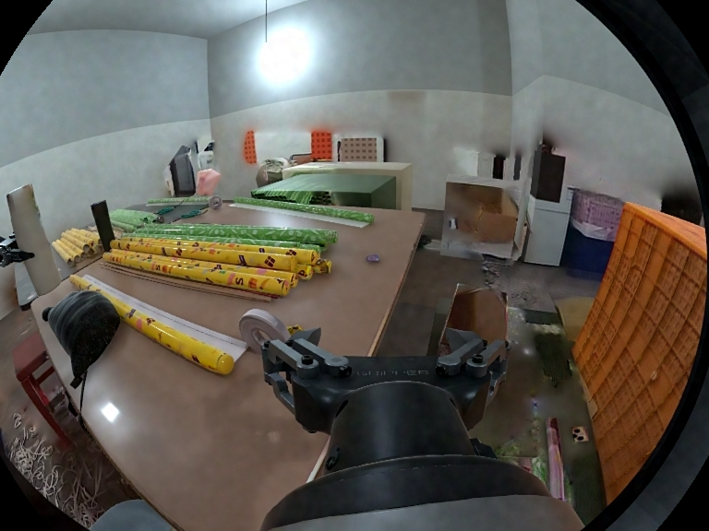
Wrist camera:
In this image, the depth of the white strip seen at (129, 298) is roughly 44.5 centimeters.
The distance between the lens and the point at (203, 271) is 49.2 centimeters.
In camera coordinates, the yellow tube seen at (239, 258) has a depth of 50.5 centimeters.
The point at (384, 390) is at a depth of 8.4 centimeters.
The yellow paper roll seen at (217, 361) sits 29.0 centimeters from the camera.
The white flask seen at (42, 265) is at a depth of 26.1 centimeters.
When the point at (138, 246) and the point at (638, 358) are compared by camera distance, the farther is the point at (138, 246).
